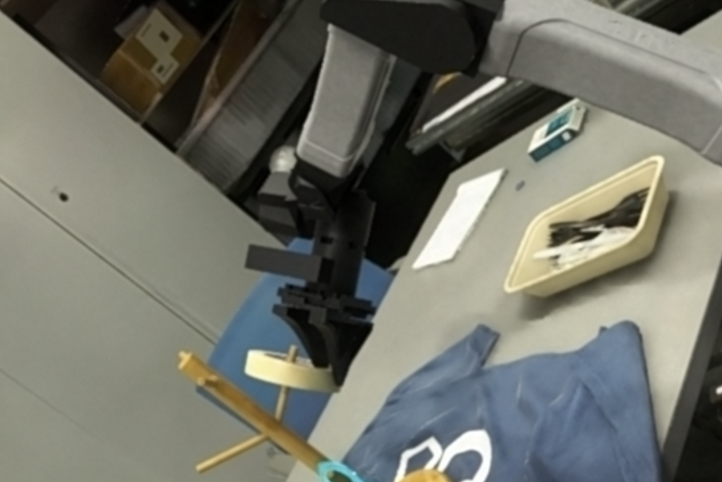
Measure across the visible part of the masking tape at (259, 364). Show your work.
True span ≈ 10.1 cm
Edges: (247, 362), (334, 380)
Apparent span = √((334 - 247)² + (380 - 362)²) = 89 px
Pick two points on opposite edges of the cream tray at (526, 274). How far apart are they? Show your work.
True span ≈ 22.1 cm
Edges: (507, 278), (668, 197)
Apparent span = √((668 - 507)² + (278 - 197)²) = 180 px
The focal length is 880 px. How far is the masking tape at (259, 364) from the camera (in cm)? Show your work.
Distance from the camera = focal length · true span / apparent span = 880 · 10.1 / 89 = 99.9 cm
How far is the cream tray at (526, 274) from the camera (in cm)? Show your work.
Distance from the camera = focal length · true span / apparent span = 880 · 22.1 / 180 = 108.0 cm
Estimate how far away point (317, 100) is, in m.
0.785
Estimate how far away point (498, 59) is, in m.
0.646
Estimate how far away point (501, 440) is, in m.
1.034
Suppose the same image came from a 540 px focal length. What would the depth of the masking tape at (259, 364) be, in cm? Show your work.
Distance from the camera = focal length · true span / apparent span = 540 · 10.1 / 89 = 61.3 cm
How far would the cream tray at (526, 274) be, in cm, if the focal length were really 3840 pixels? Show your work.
Distance from the camera = focal length · true span / apparent span = 3840 · 22.1 / 180 = 471.5 cm
